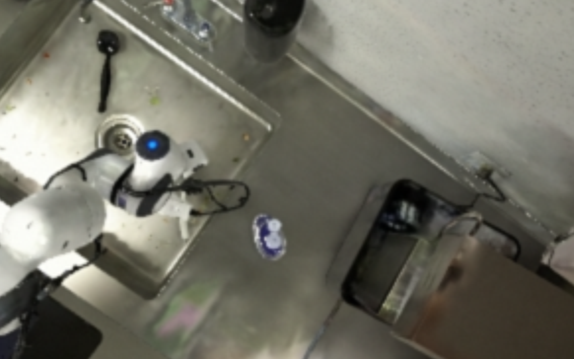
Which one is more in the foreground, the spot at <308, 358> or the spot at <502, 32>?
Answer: spot at <502, 32>
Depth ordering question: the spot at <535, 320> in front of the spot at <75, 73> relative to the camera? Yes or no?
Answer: Yes
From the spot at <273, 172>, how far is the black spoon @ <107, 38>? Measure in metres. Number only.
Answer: 0.57
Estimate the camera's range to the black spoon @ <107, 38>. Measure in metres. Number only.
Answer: 1.50
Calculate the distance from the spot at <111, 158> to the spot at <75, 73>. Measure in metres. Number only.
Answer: 0.43
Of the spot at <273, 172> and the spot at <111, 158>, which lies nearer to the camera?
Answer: spot at <111, 158>
